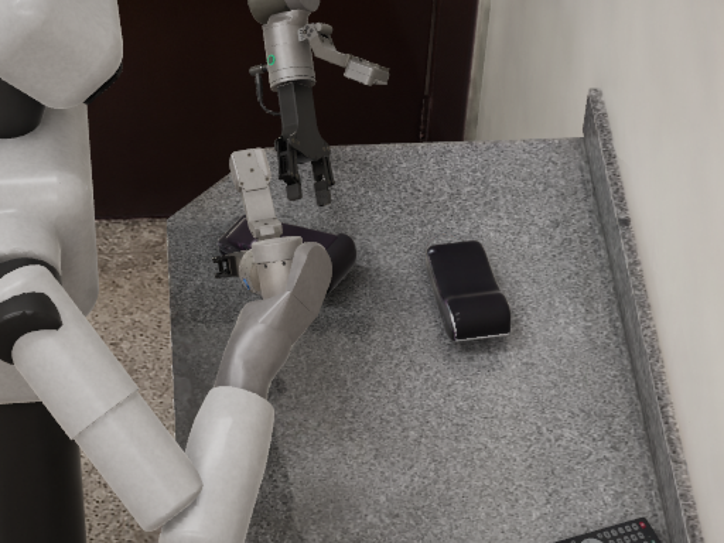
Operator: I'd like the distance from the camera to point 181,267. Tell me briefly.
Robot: Point 181,267 appears at a camera distance of 3.24 meters.
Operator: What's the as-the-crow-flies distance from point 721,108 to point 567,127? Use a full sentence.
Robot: In the real scene, point 721,108 and point 567,127 are separated by 0.93 meters, point to point.
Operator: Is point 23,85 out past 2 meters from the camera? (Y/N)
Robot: Y.
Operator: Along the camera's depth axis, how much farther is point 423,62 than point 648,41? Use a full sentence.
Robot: The additional distance from the camera to point 423,62, beyond point 648,41, is 1.37 meters.
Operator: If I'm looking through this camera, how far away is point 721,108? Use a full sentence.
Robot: As far as I can tell, point 721,108 is 2.74 meters from the camera.
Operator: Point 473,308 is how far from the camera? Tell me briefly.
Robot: Point 473,308 appears at a camera distance of 3.13 meters.
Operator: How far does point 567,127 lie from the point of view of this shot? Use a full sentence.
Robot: Seen from the camera, point 567,127 lies at a depth of 3.66 meters.
